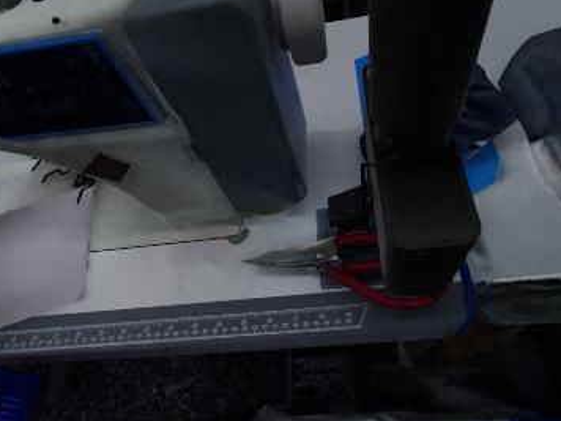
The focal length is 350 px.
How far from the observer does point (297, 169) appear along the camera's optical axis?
336mm

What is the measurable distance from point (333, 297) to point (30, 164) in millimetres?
504

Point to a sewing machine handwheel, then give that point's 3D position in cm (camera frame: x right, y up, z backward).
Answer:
(295, 21), at (1.3, 13.2, -24.8)

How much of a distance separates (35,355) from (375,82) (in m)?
0.420

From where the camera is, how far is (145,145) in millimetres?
316

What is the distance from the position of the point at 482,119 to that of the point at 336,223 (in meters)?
0.219

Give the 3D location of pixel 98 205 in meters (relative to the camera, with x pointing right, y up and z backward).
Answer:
(-0.230, 0.005, -0.478)

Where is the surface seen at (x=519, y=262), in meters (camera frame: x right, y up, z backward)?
(0.223, -0.049, -0.297)

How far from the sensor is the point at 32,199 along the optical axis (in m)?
0.517

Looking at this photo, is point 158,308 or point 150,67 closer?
point 150,67

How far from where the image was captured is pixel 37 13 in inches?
10.20

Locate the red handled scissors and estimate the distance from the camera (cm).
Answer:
(320,260), 32.9 cm

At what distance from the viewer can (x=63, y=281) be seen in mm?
416

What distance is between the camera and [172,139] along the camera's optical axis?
1.010 ft

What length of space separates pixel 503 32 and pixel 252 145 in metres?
0.437

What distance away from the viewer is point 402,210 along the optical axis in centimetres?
17.1

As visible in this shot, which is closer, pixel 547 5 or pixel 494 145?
pixel 494 145

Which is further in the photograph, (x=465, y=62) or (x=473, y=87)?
(x=473, y=87)

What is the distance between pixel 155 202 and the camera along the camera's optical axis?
15.09 inches
